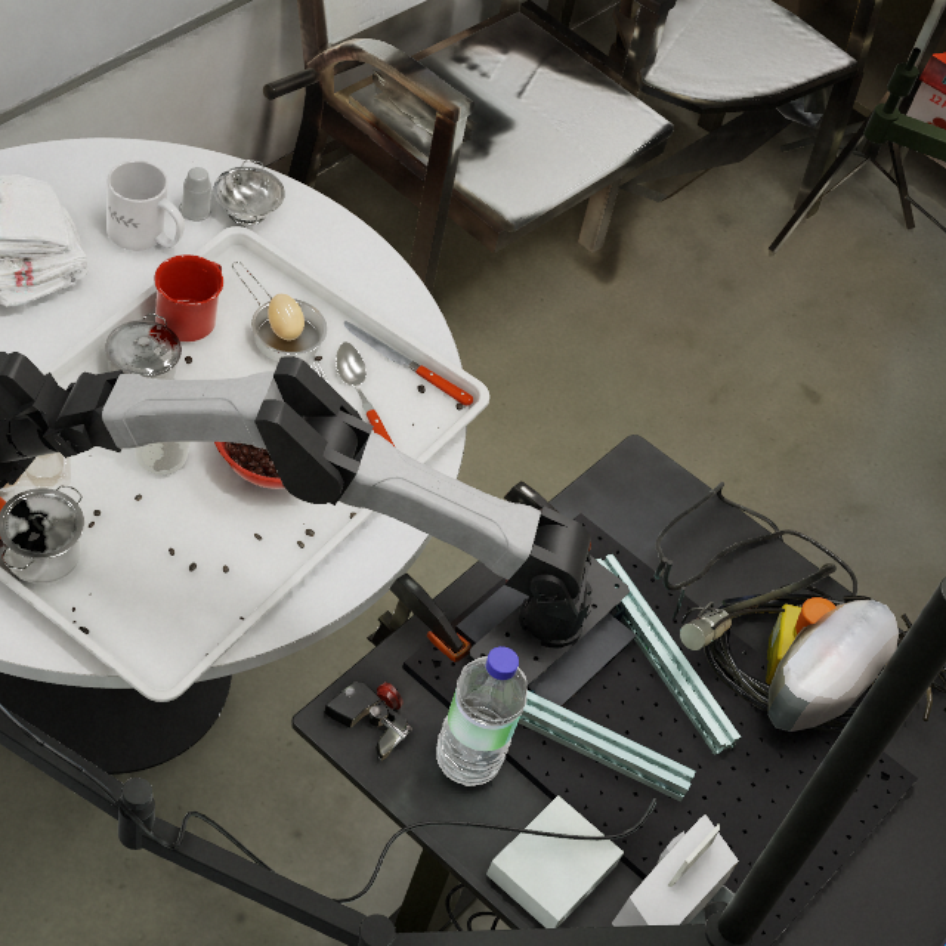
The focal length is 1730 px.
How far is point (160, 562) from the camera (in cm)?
207.1
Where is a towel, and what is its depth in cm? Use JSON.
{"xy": [40, 218], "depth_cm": 230.5}
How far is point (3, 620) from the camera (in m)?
2.008
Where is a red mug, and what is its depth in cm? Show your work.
Position in the image: (184, 308)
Edge pixels: (188, 254), (188, 341)
Size in the image = 341 − 254 = 87 px
True size ≈ 11.4 cm
Depth = focal length × true size ÷ size in the image = 1730 × 11.4 ÷ 87 = 226.7 cm
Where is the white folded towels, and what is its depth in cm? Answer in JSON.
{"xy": [8, 290], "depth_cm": 228.5}
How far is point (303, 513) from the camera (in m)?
2.134
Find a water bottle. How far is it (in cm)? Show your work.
Position in the image: (475, 733)
Edge pixels: (450, 703), (515, 727)
Size in the image = √((515 − 450)² + (727 − 703)²) = 69 px
True size ≈ 6.7 cm
Depth = focal length × true size ÷ size in the image = 1730 × 6.7 ÷ 69 = 168.0 cm
